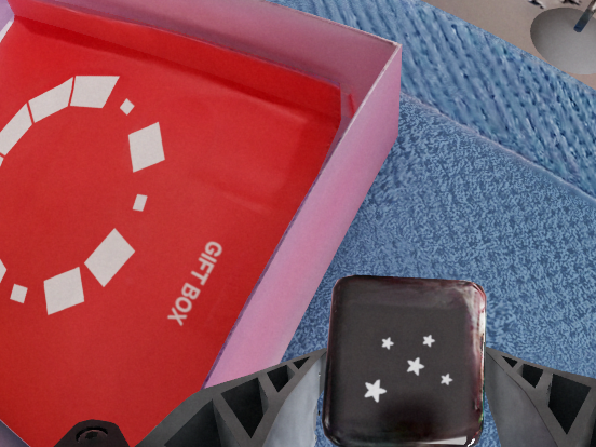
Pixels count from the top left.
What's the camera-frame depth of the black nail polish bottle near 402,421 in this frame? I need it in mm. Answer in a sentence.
The depth is 97 mm.
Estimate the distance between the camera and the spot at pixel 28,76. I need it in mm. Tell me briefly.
Somewhere near 300 mm.
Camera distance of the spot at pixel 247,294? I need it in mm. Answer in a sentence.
I'd say 226 mm.
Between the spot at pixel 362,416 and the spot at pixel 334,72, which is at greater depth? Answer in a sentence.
The spot at pixel 334,72 lies farther out.
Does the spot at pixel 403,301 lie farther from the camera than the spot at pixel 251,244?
No
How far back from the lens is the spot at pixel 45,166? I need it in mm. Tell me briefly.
Close to 272 mm.
